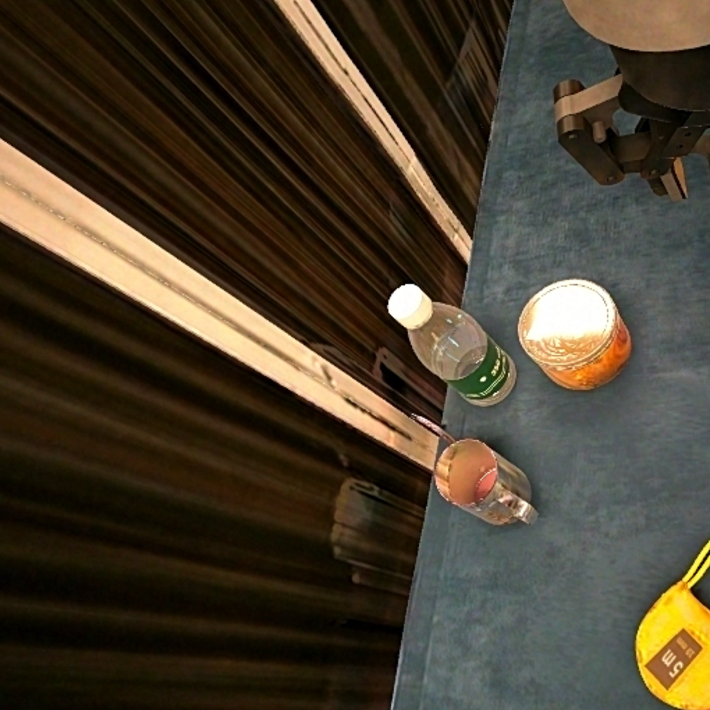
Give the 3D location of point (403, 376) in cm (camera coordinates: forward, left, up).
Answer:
(80.9, -6.6, -3.0)

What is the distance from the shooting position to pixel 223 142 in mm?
600

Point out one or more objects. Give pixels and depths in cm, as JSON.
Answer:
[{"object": "yellow tape measure", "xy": [675, 642], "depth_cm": 39.8}, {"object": "clear bottle", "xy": [448, 348], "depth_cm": 50.1}, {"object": "silver metal pitcher", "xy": [458, 471], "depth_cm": 53.2}]

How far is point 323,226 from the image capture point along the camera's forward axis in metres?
0.731

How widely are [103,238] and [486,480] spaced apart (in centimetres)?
38.8

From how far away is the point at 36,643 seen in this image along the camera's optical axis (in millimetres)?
373

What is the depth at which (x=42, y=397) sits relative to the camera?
0.381 metres

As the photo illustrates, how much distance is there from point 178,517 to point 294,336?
0.223 m

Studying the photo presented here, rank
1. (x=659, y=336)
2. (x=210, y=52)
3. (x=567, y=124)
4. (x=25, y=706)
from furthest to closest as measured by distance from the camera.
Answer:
1. (x=210, y=52)
2. (x=659, y=336)
3. (x=25, y=706)
4. (x=567, y=124)

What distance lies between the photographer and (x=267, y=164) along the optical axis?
0.660m

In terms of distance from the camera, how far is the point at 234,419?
0.509 metres

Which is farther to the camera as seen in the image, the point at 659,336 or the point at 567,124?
the point at 659,336

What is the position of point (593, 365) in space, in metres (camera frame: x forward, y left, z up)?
(0.502, -0.203, -0.009)

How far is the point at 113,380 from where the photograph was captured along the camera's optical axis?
0.422m

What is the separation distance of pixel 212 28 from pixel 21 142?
315 millimetres

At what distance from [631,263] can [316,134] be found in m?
0.437

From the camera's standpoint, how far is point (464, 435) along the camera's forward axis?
590mm

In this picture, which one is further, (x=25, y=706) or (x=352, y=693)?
(x=352, y=693)
